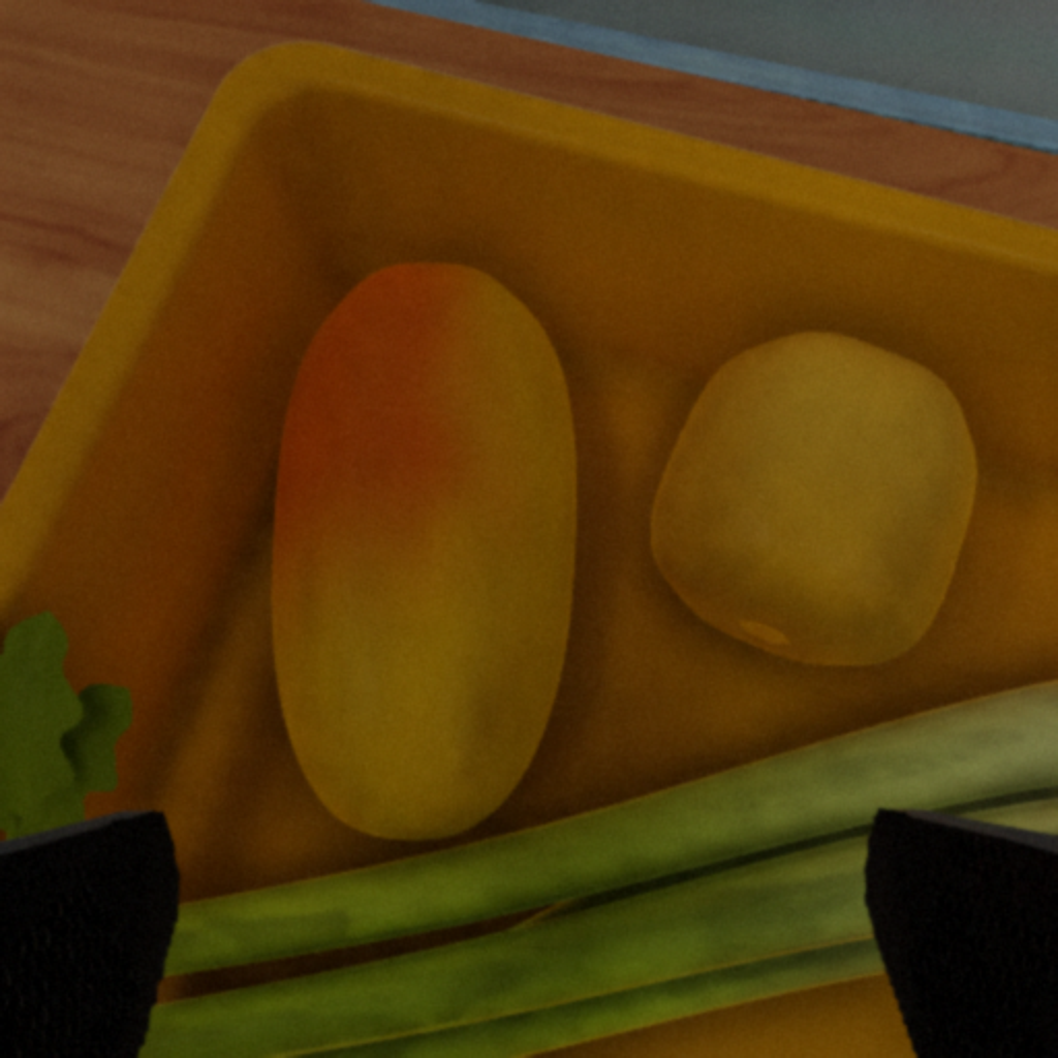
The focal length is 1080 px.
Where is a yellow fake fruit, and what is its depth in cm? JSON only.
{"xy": [823, 478], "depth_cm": 19.8}
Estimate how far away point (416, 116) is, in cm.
21.8
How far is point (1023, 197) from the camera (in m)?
0.287
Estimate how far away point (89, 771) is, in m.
0.166
